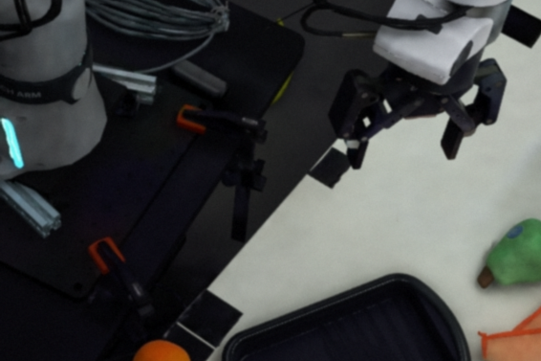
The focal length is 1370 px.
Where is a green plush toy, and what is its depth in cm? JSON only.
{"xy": [529, 247], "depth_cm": 147.3}
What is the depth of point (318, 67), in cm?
265.3
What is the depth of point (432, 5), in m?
1.046
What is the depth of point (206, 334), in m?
1.433
